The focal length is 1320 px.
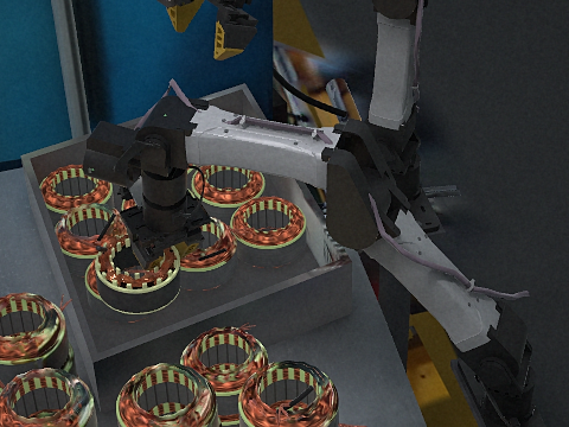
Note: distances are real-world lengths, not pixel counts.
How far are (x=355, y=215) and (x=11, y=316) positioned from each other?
0.44 metres

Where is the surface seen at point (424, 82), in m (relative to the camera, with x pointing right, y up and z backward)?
(0.376, 0.351, -3.547)

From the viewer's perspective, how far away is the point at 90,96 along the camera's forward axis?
83.96 inches

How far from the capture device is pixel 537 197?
3177mm

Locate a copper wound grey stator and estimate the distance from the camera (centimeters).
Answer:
[113,291], 173.0 centimeters

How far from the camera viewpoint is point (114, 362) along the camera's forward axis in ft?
5.66

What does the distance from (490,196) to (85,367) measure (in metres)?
1.58

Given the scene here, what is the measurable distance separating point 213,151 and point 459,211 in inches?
64.98

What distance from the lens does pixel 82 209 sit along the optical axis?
6.465 ft

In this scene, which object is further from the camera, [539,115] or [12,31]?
[539,115]

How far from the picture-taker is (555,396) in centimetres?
269.9

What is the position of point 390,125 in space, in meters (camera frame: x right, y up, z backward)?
(0.157, 0.130, -1.955)

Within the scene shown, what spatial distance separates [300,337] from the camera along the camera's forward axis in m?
1.87

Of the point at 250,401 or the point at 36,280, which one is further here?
the point at 36,280

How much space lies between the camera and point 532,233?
3080mm

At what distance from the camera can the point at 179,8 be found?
6.400ft

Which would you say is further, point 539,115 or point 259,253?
point 539,115

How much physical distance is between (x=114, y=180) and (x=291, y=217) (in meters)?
0.38
